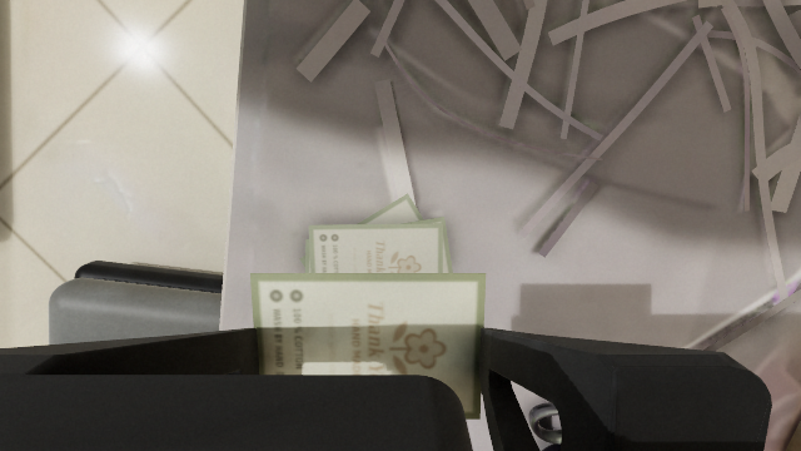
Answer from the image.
To get the tool pointing straight at the long white paper strip @ (401, 168), which way do I go and by how much?
Right: 0.4 in, up: 1.7 in

How far must the jaws travel forward to reach the level of the long white paper strip @ (401, 168)?
4.1 in

In this image, how far are the gripper's fingertips from the card @ (448, 263)?
4.1 in

